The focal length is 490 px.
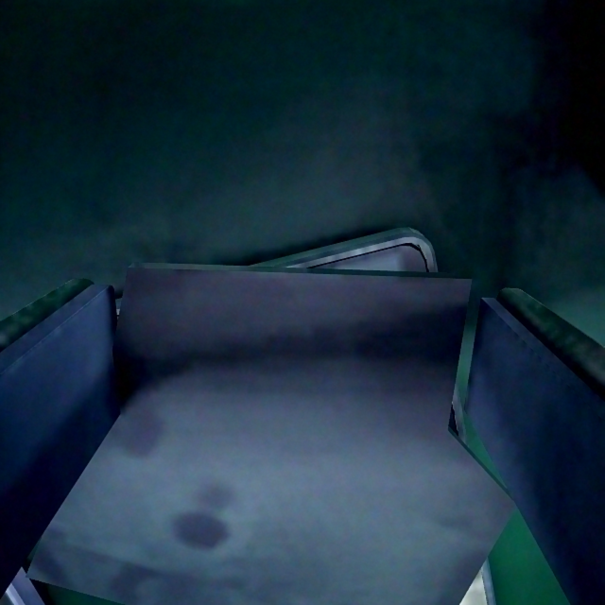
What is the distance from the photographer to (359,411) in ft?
0.261

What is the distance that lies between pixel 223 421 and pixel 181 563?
0.033 metres

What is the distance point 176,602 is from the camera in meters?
0.096

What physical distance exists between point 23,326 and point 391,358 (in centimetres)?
5.1

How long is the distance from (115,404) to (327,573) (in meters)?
0.051

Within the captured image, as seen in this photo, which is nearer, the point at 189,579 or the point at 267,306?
the point at 267,306

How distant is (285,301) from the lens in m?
0.073

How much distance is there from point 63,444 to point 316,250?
0.182 ft

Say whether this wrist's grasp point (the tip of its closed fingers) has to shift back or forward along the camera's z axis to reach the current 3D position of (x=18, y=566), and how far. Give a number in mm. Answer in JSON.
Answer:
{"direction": "back", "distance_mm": 28}

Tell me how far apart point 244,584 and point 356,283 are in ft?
0.210

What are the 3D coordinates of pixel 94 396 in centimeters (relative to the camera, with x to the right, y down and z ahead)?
(-3.0, 1.3, 7.0)

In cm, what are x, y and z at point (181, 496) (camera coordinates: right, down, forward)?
(-2.1, 3.4, 8.6)

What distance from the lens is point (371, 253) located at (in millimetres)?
93

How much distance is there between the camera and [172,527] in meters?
0.089

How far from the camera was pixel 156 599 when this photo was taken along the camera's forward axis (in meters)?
0.096

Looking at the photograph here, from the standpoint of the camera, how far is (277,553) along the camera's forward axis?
9.1 cm

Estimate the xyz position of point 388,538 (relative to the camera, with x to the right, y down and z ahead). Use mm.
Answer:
(16, 43, 89)

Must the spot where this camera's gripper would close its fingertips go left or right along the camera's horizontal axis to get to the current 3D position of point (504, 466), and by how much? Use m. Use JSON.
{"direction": "right", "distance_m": 0.028}

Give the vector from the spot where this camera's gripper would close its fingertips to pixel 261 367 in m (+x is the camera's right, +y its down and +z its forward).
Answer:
(-0.005, 0.002, -0.003)

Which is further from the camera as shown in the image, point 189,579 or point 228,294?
point 189,579

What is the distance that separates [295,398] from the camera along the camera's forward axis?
0.079 m

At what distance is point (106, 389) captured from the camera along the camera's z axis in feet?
0.244

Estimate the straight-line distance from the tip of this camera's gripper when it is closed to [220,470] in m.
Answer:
0.025

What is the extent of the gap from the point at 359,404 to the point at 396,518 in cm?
2.5
